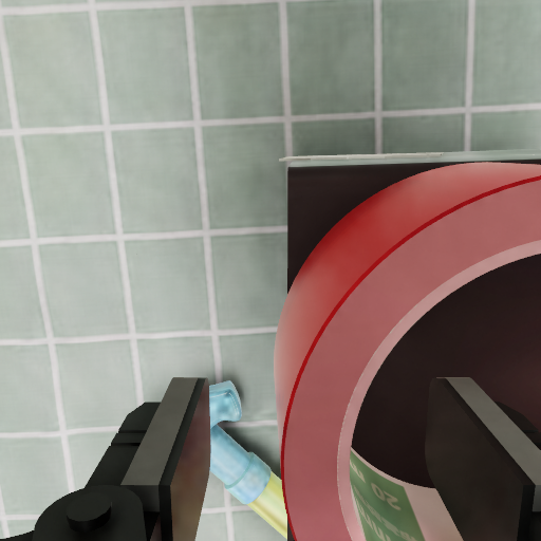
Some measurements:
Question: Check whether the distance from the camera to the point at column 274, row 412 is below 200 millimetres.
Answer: No.

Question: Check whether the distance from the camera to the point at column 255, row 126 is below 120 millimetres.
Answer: No.

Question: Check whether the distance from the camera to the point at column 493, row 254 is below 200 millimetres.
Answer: Yes.

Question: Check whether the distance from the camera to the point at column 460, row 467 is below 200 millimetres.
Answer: Yes.

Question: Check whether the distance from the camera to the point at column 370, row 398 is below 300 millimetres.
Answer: Yes.

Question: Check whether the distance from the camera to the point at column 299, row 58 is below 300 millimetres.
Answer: Yes.

